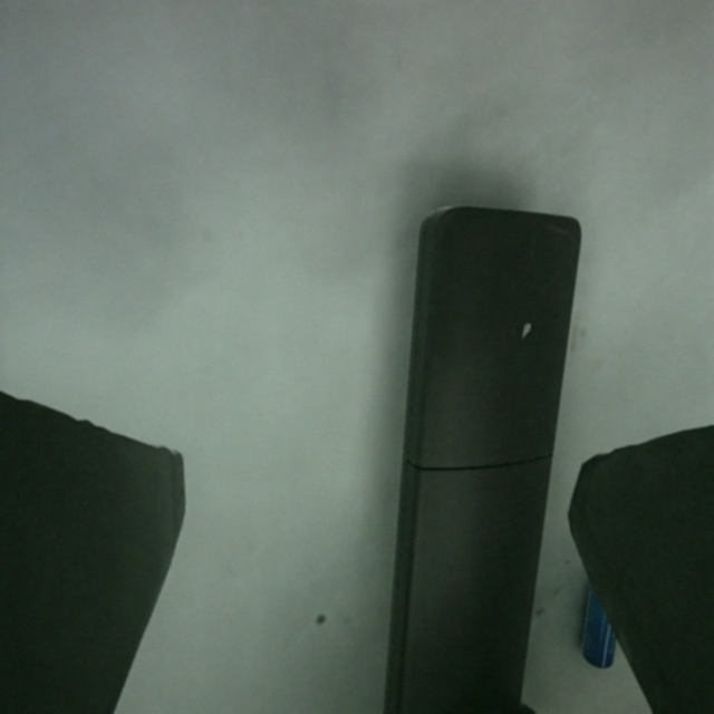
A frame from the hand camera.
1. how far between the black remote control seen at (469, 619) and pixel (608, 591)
~6.8 cm
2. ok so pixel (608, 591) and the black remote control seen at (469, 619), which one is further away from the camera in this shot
The black remote control seen at (469, 619)
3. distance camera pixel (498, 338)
~11.4 cm
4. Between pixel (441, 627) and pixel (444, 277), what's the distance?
~8.1 cm
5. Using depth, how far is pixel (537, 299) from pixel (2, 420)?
~10.4 cm
